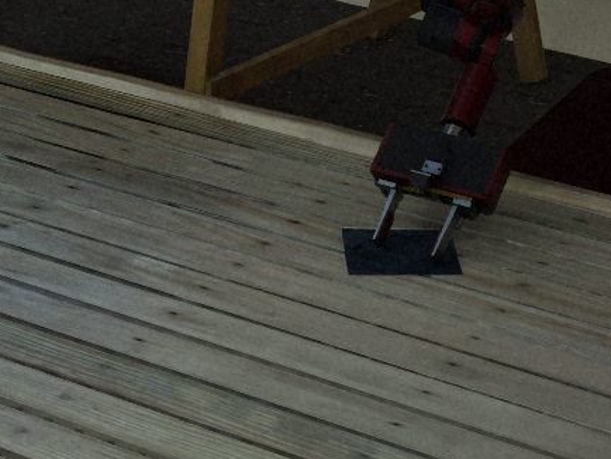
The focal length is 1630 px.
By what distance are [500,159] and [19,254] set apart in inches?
23.65

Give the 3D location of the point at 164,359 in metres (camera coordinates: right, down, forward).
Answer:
(-0.155, 0.143, 1.785)

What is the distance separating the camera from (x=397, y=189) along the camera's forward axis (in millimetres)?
2036

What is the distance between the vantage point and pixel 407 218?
211.6cm

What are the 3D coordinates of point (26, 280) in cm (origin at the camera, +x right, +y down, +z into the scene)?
(-33.2, 6.1, 193.5)

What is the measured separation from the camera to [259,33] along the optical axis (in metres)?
3.833

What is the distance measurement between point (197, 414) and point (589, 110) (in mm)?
1127

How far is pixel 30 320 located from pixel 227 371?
250mm

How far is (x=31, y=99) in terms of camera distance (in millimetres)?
2438

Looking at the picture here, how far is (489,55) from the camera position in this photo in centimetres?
207.3

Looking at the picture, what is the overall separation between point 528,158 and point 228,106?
450 mm

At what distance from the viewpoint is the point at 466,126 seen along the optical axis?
205.0cm

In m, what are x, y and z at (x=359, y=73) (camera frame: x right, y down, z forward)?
(0.120, -0.344, 3.625)

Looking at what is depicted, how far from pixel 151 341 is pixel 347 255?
1.018 ft

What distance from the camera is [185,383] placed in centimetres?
174.2

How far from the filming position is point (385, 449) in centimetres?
163.9

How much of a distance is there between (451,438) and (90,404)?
0.377 meters

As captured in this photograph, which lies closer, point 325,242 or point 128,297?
point 128,297

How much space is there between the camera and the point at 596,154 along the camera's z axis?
2435 mm
